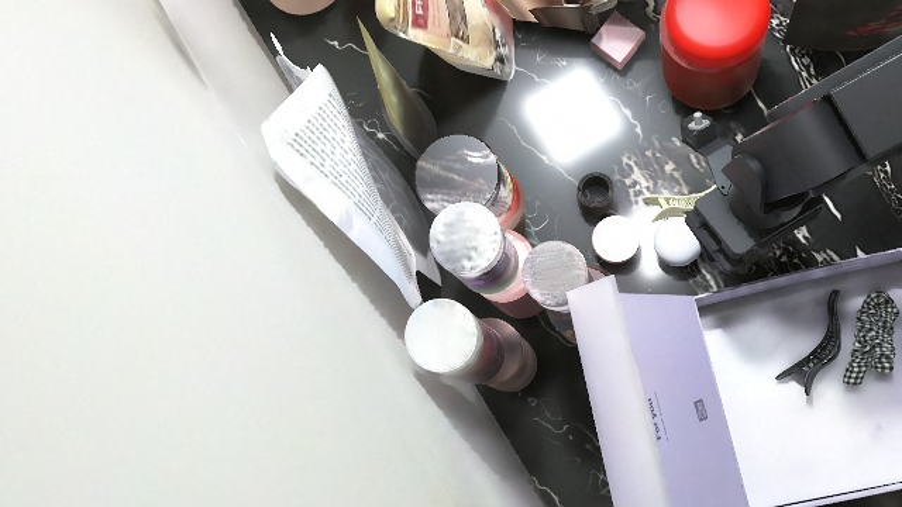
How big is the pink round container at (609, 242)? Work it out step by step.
Real span ≈ 5.2 cm
Opposite edges: (615, 215), (615, 263)
Apparent span = 263 - 215 = 48 px
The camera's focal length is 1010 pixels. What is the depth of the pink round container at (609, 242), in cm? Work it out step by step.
Depth = focal length × real span / apparent span = 1010 × 5.2 / 48 = 109.4 cm
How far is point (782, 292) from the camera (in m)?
1.07
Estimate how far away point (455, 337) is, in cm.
79.9
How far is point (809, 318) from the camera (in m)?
1.06
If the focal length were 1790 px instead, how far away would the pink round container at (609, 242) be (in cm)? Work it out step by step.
Depth = focal length × real span / apparent span = 1790 × 5.2 / 48 = 193.9 cm
